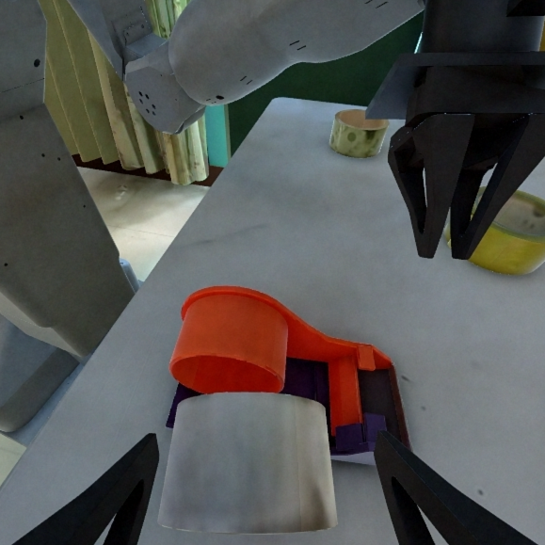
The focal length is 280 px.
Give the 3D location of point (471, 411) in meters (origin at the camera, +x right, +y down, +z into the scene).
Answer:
(0.150, 0.106, 0.217)

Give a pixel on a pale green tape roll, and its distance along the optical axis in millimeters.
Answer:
[349,128], 458 millimeters

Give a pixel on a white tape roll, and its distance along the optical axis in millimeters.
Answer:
[218,480], 110 millimeters

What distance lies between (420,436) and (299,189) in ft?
1.063

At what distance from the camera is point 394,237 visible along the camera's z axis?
35.1 cm

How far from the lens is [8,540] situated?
0.151 meters

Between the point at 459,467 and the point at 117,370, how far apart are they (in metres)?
0.260

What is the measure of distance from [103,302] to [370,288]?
48.7 centimetres

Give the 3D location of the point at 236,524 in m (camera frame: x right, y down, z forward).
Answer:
(-0.014, 0.094, 0.101)

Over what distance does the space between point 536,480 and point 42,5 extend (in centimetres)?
198.0

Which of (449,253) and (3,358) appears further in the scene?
(3,358)

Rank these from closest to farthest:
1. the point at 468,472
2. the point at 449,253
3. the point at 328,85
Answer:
the point at 468,472, the point at 449,253, the point at 328,85

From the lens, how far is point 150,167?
1565 millimetres

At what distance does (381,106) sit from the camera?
18.9 cm

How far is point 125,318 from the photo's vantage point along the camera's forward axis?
0.828 ft

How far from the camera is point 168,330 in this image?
0.247m

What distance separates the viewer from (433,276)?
0.310 metres

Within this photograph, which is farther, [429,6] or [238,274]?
[238,274]

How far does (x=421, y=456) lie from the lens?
0.194 metres
